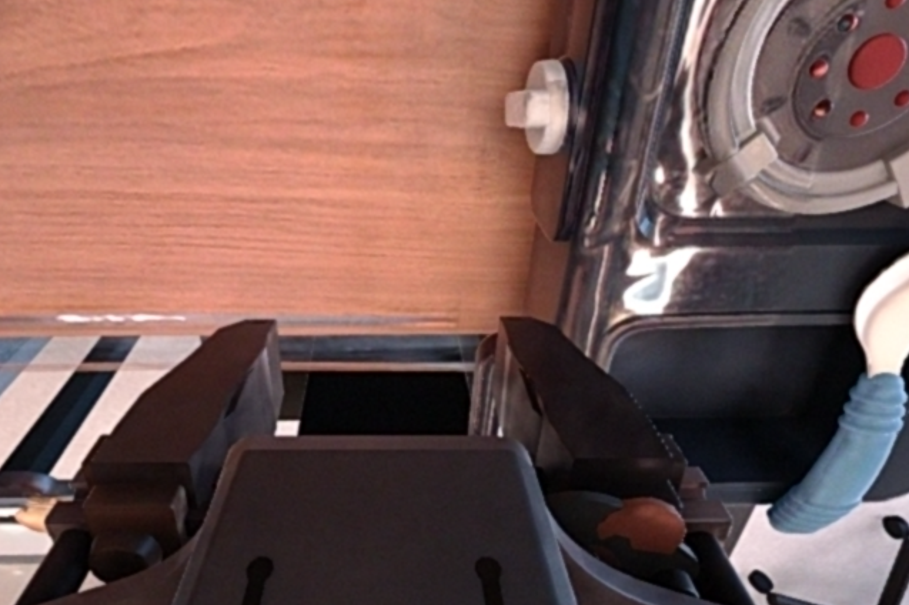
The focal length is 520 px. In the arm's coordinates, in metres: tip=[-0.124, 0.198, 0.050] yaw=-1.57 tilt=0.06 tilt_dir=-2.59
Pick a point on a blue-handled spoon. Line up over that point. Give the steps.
Blue-handled spoon: pixel (884, 300)
Where the gripper would land: (384, 211)
Error right in the image ~ 0.151 m
Error up in the image ~ -0.010 m
Image right, in the arm's axes = (cos(yaw), sin(yaw)) = (cos(-1.57), sin(-1.57)) = (0.001, -1.000)
Image up, in the arm's axes = (-sin(yaw), cos(yaw)) = (1.000, 0.001)
Move = error right * image right + error up * image up = 0.151 * (0.001, -1.000) + (-0.010) * (1.000, 0.001) = (-0.010, -0.151) m
Goal = tip + move = (-0.124, 0.198) + (-0.010, -0.151) = (-0.134, 0.047) m
Distance to move = sqrt((-0.010)**2 + (-0.151)**2) = 0.151 m
Lined up before moving (within 0.02 m)? 0.151 >= 0.02, so no
